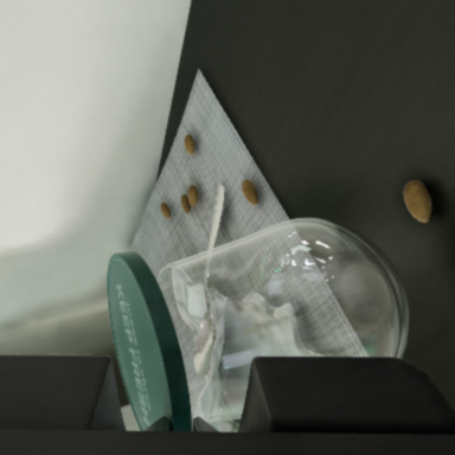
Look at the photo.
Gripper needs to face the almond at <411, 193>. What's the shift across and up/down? right by 10.2 centimetres and up by 6.4 centimetres
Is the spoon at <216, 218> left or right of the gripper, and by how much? right by 3.0 centimetres
